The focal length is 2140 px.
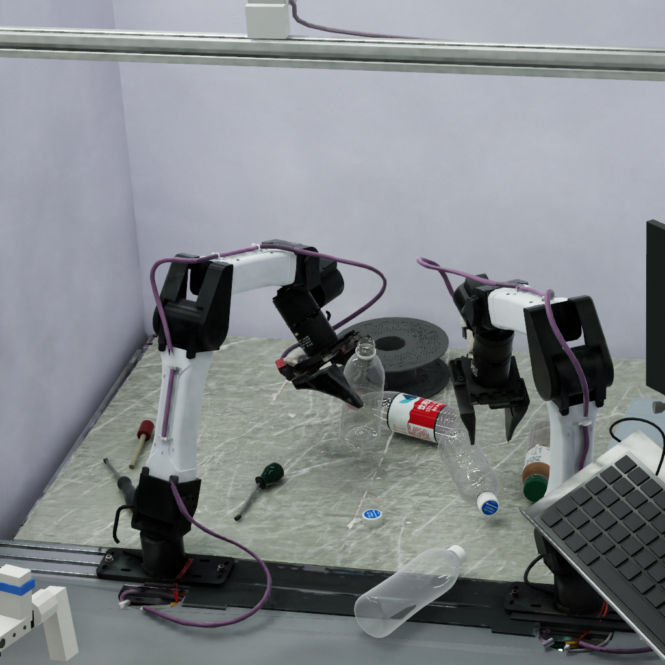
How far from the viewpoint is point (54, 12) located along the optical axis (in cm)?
338.7

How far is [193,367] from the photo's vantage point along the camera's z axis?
3068 mm

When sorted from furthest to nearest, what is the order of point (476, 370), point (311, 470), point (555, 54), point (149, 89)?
point (149, 89)
point (311, 470)
point (476, 370)
point (555, 54)

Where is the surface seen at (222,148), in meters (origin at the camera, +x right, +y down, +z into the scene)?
(-0.190, -0.318, 3.701)

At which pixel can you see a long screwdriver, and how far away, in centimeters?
[276,473], 335.7 centimeters

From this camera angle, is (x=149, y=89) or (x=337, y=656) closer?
(x=337, y=656)

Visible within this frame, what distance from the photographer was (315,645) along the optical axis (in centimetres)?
297.6

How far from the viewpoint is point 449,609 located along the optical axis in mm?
3026

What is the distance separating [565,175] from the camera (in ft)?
11.69

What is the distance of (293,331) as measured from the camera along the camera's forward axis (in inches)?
129.82

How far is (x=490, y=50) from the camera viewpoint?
2375 millimetres

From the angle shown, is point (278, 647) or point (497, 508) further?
point (497, 508)

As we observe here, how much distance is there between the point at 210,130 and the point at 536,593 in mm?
1095

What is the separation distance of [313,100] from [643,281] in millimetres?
633

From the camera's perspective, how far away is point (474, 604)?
3037 millimetres

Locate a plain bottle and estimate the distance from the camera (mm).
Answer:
(435, 577), 3015 mm

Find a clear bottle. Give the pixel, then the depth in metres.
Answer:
(364, 425), 3.306 metres

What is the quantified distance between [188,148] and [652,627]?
1.58 meters

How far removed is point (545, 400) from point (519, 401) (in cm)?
33.2

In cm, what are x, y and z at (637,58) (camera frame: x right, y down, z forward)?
(33.2, -29.8, 233.2)
